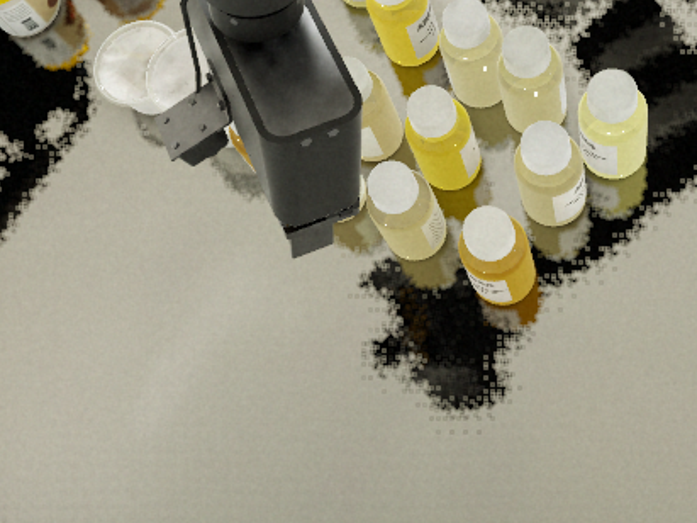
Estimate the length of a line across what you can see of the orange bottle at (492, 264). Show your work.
True span ≈ 3.9 cm
Opposite edges: (468, 273), (530, 253)
Span in the image = sqrt((530 - 468)^2 + (273 - 253)^2) = 65 px
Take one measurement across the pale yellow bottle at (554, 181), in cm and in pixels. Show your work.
True span ≈ 4.1 cm
Opposite edges: (519, 188), (584, 177)
Span in the image = sqrt((584 - 519)^2 + (188 - 177)^2) = 66 px
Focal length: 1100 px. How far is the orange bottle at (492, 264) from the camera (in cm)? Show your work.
Depth = focal length * true span / span in the image = 1100 * 3.9 / 65 = 66.0 cm
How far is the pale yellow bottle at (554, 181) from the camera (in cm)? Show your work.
Depth = focal length * true span / span in the image = 1100 * 4.1 / 66 = 68.3 cm
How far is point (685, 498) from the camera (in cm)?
65.2
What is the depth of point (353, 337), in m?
0.74
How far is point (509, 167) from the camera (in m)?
0.76
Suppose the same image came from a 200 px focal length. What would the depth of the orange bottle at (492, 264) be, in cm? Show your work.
Depth = focal length * true span / span in the image = 200 * 3.9 / 65 = 12.0 cm
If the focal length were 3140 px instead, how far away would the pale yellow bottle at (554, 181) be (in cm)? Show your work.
Depth = focal length * true span / span in the image = 3140 * 4.1 / 66 = 195.1 cm
